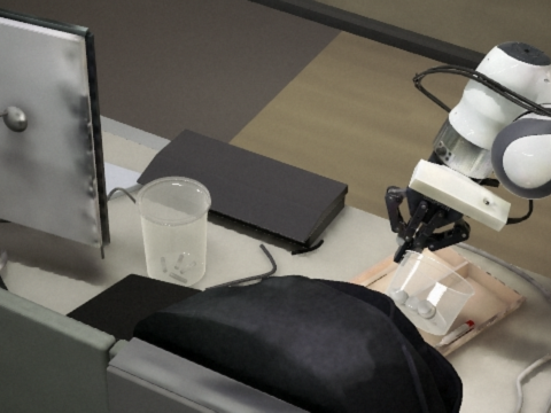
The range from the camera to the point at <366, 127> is 12.7 ft.
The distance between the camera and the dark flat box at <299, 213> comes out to 7.8 ft.
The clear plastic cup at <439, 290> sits 6.8 ft from the camera.
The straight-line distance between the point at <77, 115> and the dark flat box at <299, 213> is 1.4 ft.
